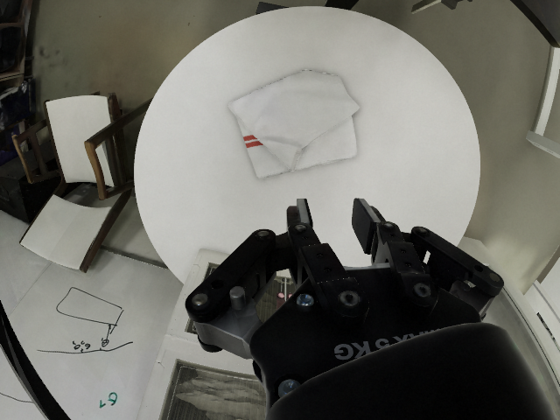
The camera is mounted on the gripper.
Question: In terms of distance to the camera, which is greater: pixel column 70, row 273 or pixel column 473, row 163?
Answer: pixel column 70, row 273

Question: What's the camera depth reading for the white cloth @ column 276, row 126? Give it in inches. A rough figure will do.
Answer: 18 in

Question: For this image, determine the depth of pixel column 368, row 1. Give it in inches. A rough figure will do.
Answer: 32 in

Question: What's the 3D distance pixel column 385, row 81 to pixel column 368, row 1? Give it in inches. A rough figure will do.
Answer: 35 in

